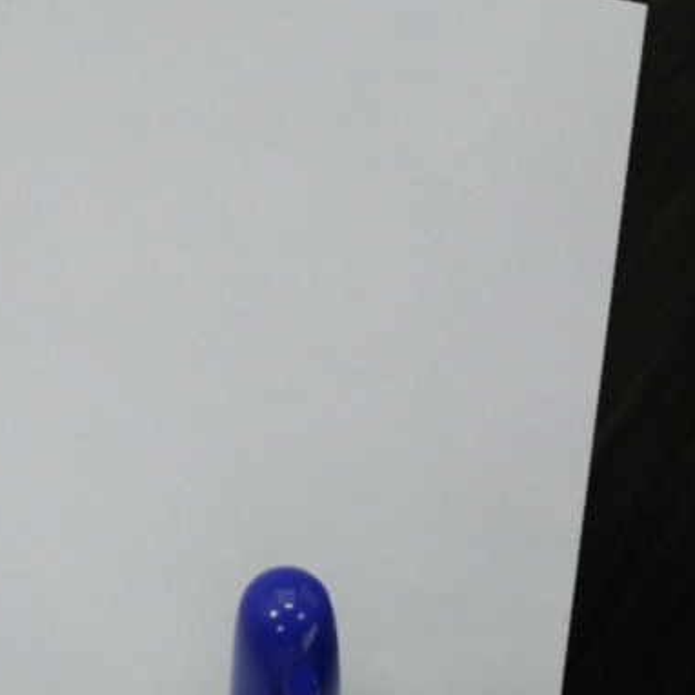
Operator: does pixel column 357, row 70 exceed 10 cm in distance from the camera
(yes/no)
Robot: yes
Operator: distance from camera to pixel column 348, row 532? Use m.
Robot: The depth is 0.271 m.
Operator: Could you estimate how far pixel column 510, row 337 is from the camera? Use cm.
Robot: The camera is 28.3 cm from pixel column 510, row 337.
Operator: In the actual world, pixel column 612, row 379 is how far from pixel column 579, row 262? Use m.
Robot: ~0.684 m
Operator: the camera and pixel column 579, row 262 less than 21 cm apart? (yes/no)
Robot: no
